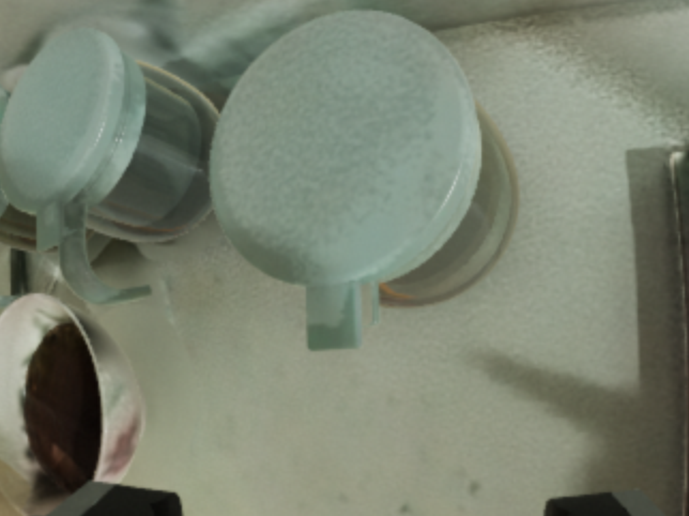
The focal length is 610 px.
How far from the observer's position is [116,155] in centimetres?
23.3

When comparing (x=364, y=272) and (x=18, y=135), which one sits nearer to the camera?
(x=364, y=272)

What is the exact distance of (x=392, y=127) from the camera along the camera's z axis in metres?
0.161

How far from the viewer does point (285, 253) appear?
17.0cm

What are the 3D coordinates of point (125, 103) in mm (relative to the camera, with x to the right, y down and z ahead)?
(-91, -62, 232)

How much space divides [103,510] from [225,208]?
11.8 centimetres

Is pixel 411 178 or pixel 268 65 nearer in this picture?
pixel 411 178

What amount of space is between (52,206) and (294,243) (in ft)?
0.397

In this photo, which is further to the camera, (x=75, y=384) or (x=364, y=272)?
(x=75, y=384)

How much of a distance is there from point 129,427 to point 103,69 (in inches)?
6.23

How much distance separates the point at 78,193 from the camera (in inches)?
9.26

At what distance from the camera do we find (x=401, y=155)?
15.9 centimetres

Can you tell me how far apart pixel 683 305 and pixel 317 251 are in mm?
137

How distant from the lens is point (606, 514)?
0.237 feet

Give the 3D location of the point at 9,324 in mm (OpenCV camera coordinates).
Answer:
(-183, 37, 295)

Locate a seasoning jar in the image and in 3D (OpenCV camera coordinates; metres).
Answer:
[424, 202], at (0.021, -0.014, 0.154)

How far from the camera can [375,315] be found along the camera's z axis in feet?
0.562

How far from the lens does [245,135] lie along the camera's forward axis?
184mm
